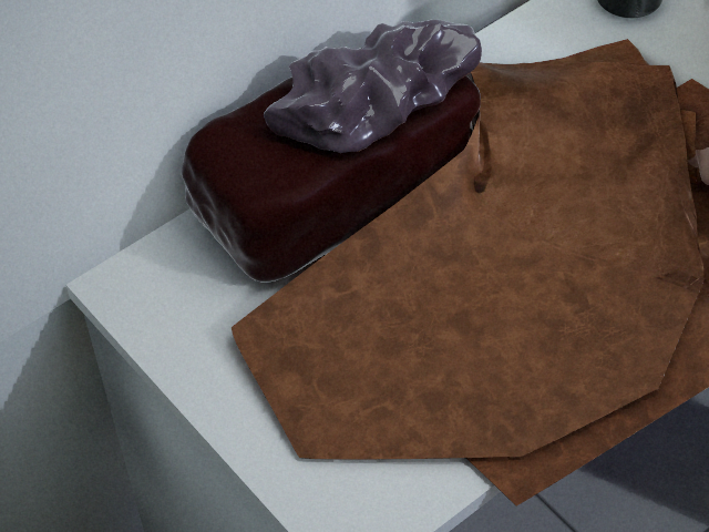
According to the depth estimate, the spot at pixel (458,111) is 174 cm from the camera.
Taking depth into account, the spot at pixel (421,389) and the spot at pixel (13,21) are 56 cm apart.
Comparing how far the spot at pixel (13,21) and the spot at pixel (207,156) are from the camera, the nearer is the spot at pixel (13,21).
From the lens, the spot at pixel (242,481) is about 159 cm away.
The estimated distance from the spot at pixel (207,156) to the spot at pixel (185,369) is 23 cm.
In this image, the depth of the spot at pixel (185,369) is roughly 168 cm.
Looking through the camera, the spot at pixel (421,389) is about 164 cm away.
